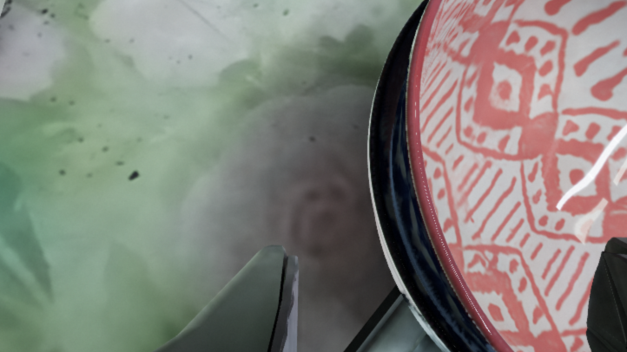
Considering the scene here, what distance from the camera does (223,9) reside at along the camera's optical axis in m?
0.219

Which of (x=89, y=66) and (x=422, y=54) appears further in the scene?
(x=89, y=66)

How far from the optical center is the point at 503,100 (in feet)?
0.620

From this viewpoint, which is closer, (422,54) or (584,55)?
(422,54)

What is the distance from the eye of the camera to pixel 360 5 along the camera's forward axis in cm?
22.7

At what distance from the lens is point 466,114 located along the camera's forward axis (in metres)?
0.183

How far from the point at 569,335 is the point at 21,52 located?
16.0 centimetres

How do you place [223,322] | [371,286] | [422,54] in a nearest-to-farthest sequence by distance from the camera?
[223,322], [422,54], [371,286]

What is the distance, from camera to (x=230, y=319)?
6.1cm

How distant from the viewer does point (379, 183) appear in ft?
0.477

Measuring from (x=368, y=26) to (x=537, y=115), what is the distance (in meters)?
0.060

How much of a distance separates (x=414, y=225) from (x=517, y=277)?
0.180 feet

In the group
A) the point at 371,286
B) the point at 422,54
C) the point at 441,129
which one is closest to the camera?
the point at 422,54

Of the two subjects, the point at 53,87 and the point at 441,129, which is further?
the point at 53,87

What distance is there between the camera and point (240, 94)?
210 mm

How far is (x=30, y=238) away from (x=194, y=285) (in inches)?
1.69

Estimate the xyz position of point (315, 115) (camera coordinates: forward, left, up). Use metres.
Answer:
(0.212, -0.001, 0.017)

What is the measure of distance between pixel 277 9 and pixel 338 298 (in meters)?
0.088

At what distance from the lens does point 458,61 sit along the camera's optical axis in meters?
0.176

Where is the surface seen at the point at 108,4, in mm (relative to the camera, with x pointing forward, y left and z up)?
(213, 59, 49)

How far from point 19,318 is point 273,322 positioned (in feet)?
0.457

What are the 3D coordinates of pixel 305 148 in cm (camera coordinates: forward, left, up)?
(20.8, 0.2, 0.8)

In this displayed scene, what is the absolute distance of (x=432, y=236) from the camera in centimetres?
12.4
